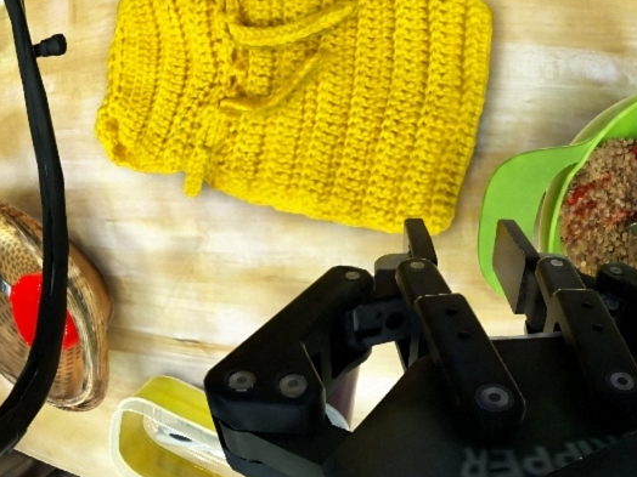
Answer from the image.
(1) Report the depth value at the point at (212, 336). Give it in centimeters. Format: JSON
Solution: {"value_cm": 36.7}
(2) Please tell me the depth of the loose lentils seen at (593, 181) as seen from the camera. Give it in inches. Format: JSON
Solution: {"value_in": 10.3}
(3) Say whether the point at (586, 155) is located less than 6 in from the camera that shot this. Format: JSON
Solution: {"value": false}
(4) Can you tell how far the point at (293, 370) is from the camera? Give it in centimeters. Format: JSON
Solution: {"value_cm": 8.3}
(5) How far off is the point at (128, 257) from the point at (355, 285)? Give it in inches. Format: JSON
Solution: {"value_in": 12.0}
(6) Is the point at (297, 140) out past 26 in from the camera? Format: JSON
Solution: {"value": false}
